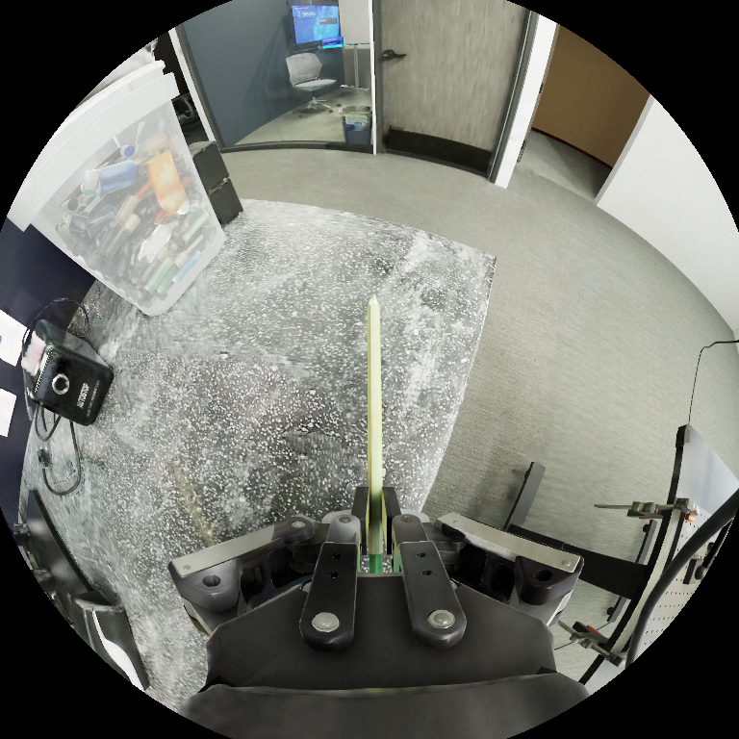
**Distance between the surface at 447,400 and the black electric pencil sharpener at 67,379 please
(1) 0.181 metres (2) 0.388 metres (3) 0.085 metres**
(2)

**Given 0.4 metres, is the surface at 166,335 nearer the camera than that?
(1) No (2) Yes**
(2)

**Tell me if the surface at 282,452 is nearer to the camera than 0.09 metres.
(1) No (2) Yes**
(1)

